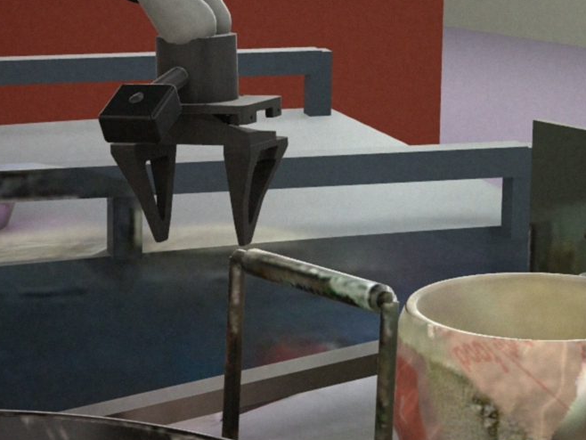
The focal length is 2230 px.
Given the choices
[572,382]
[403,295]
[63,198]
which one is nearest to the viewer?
[572,382]

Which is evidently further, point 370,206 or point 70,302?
point 370,206

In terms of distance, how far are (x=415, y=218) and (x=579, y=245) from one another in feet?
1.281

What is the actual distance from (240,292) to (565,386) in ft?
0.736

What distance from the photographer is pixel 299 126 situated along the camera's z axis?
2956mm

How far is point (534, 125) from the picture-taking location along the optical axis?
6.805 feet

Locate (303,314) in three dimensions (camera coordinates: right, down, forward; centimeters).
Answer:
(1.1, 9.9, 233.2)

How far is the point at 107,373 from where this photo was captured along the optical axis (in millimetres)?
2268

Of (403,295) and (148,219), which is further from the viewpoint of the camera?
(403,295)

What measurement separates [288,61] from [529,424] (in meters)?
1.566

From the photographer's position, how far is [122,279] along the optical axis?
2.262 metres

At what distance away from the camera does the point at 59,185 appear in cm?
220.3

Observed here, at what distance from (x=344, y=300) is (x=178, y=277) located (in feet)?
3.034

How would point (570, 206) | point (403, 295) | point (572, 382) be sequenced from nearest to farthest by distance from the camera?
point (572, 382) → point (570, 206) → point (403, 295)

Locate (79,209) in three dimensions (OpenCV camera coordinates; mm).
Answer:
(-236, -11, 2466)

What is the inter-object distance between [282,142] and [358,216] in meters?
0.877

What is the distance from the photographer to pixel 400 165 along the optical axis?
7.559ft

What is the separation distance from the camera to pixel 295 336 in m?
2.332

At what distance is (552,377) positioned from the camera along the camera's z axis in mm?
1476

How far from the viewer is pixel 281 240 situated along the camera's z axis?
7.606ft

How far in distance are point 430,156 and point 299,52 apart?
0.724 metres

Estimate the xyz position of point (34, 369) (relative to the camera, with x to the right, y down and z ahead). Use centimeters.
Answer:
(-26.0, 15.0, 224.2)

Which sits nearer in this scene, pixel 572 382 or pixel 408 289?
pixel 572 382
